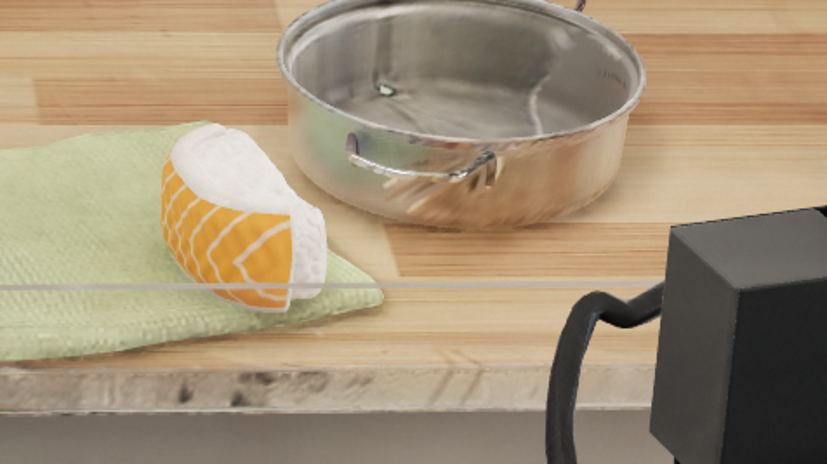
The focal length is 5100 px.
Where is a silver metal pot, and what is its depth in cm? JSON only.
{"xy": [466, 115], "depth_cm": 138.0}
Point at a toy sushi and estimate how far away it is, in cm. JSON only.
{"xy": [245, 205], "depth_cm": 124.8}
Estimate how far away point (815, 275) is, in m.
1.01
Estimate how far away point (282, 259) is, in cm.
124.9
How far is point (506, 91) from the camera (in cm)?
139.0
